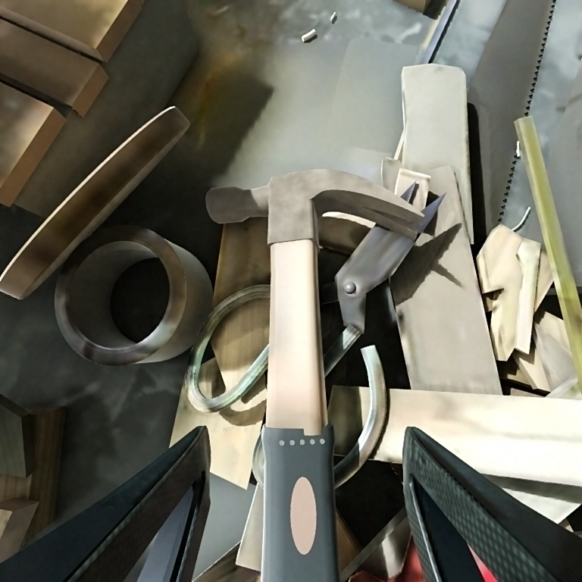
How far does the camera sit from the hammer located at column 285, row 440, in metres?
0.139 metres.

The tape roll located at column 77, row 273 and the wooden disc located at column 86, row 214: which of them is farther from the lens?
The tape roll.

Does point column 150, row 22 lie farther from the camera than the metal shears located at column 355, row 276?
Yes.

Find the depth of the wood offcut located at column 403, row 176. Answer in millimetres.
204 millimetres.

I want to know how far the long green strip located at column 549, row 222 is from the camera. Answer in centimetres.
19.8 centimetres.

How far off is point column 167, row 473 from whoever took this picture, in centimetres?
6.3 centimetres.

